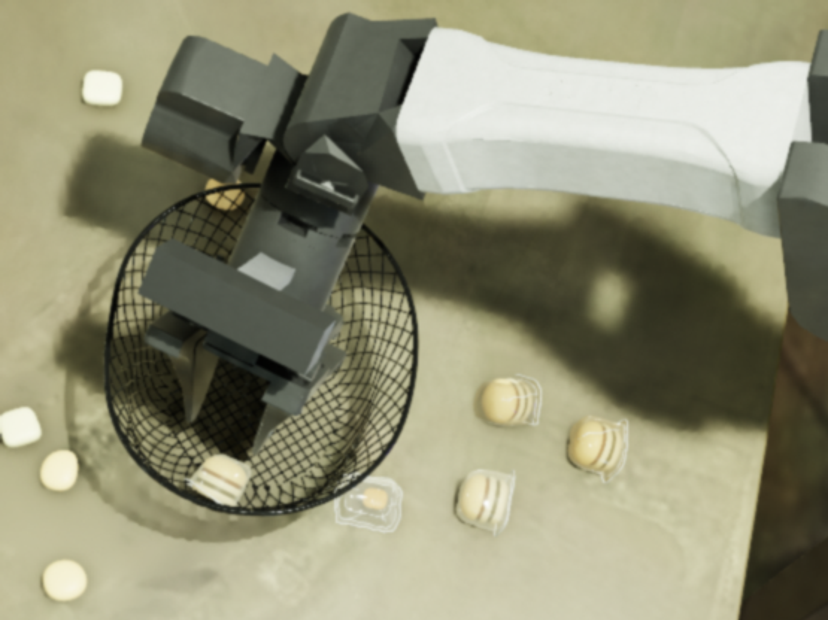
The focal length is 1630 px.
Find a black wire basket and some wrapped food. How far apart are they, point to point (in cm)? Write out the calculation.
Black wire basket: at (376, 462), depth ≈ 89.1 cm
Wrapped food: at (226, 485), depth ≈ 94.9 cm
Offset across the image ≈ 9.3 cm
Depth offset = 94.9 − 89.1 = 5.8 cm
Total distance = √(offset across the image² + depth offset²) = √(9.3² + 5.8²) = 11.0 cm
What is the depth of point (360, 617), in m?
0.965
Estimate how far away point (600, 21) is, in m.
1.157
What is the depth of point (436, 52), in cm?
75.6
